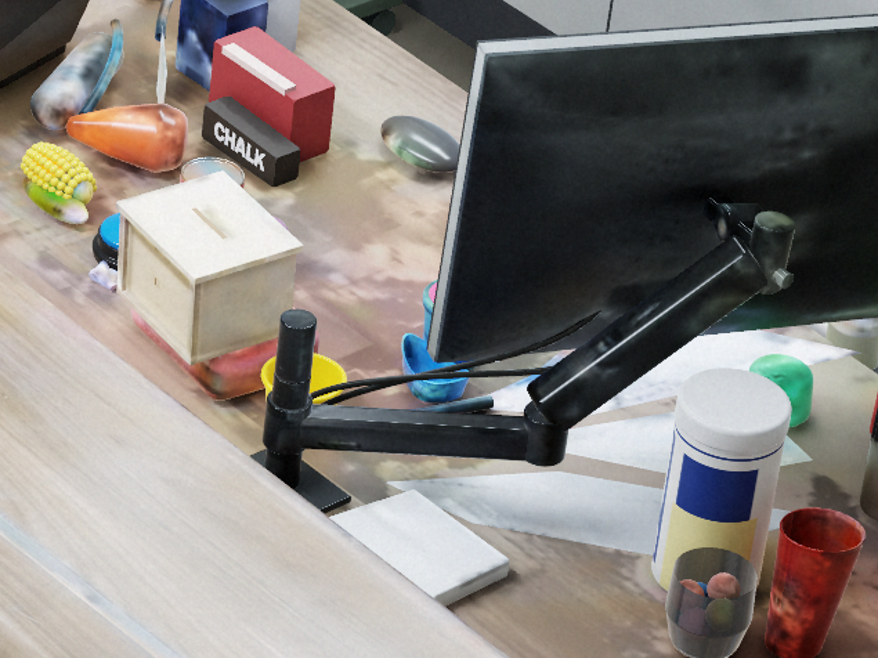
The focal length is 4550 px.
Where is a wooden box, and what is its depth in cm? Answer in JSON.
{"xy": [203, 299], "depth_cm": 449.3}
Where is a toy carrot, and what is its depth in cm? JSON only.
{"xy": [162, 143], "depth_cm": 487.8}
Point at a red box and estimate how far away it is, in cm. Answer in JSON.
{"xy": [237, 64], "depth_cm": 497.6}
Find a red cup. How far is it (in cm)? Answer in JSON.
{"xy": [805, 589], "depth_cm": 430.2}
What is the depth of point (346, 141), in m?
5.031
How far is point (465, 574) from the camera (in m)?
4.364
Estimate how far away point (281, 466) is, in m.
4.438
